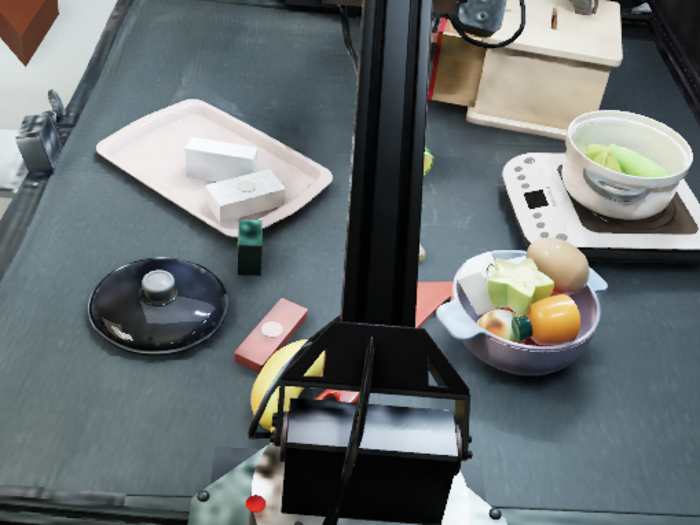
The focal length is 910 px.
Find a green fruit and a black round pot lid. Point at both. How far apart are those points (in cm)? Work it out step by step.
Green fruit: pixel (521, 276), depth ≈ 72.2 cm
Black round pot lid: pixel (180, 289), depth ≈ 78.5 cm
Offset across the image ≈ 27.9 cm
Depth offset = 78.5 - 72.2 = 6.3 cm
Total distance = sqrt(offset across the image^2 + depth offset^2) = sqrt(27.9^2 + 6.3^2) = 28.6 cm
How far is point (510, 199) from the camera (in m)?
0.909
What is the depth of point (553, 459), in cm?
69.0
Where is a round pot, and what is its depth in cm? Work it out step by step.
Location: (629, 205)
Edges: (566, 146), (679, 184)
Span in the image = sqrt((679 - 566)^2 + (184 - 146)^2) = 119 px
Physical span ≈ 10.8 cm
Depth = focal length * physical span / span in the image = 910 * 10.8 / 119 = 82.6 cm
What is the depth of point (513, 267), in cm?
73.3
